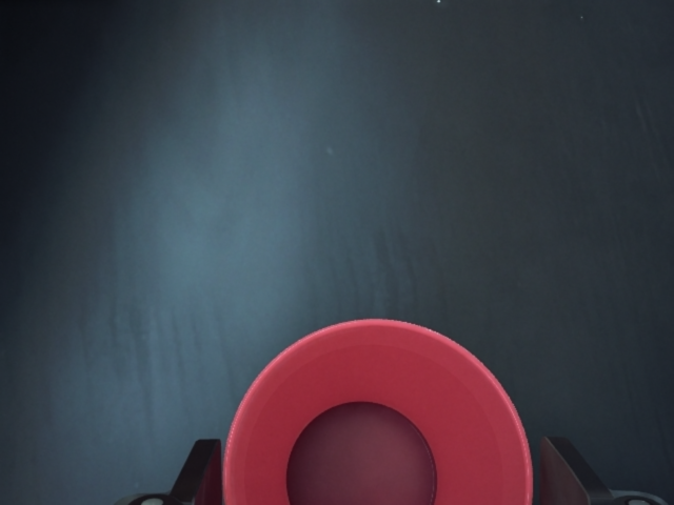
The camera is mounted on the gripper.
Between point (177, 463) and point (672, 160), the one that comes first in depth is point (177, 463).
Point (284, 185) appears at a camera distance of 0.29 m.
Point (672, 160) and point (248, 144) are 0.18 m apart.
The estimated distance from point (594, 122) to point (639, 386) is 0.11 m.
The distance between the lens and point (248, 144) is 0.30 m.
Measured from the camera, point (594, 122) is 0.31 m away.
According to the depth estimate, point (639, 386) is 0.27 m from the camera.
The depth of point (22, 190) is 0.29 m.
